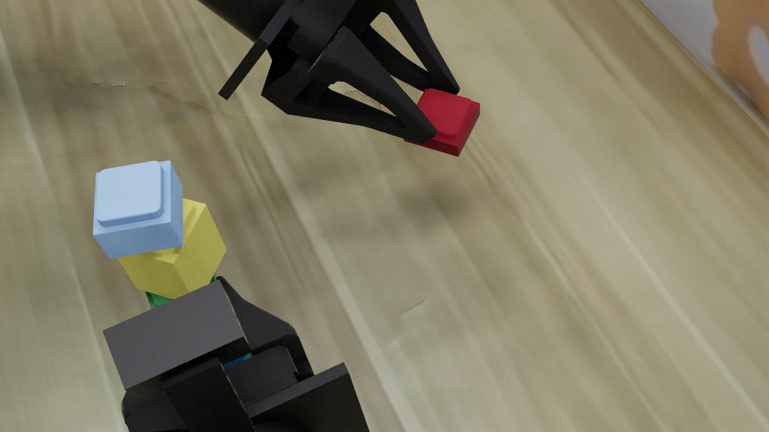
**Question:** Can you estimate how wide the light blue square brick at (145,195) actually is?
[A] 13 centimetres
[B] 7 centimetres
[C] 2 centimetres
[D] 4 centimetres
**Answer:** D

